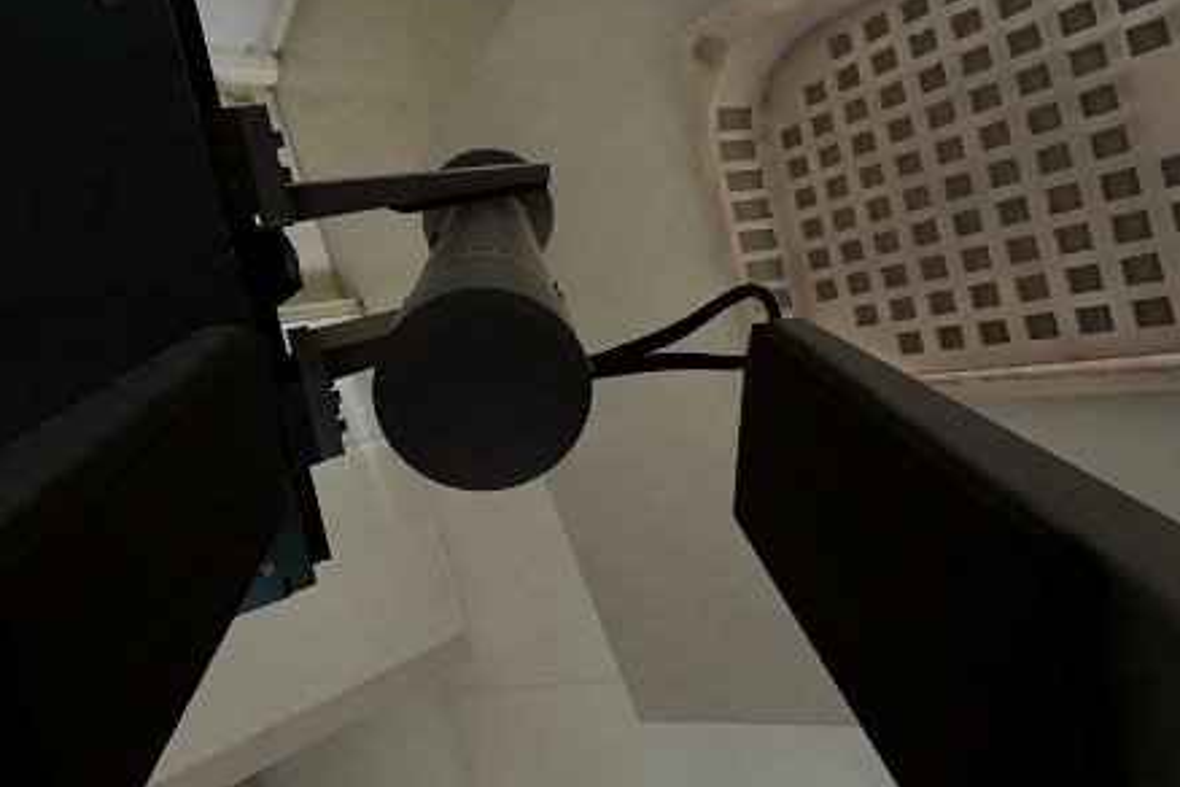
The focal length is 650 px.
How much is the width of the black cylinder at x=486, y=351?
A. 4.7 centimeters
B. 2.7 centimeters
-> B. 2.7 centimeters
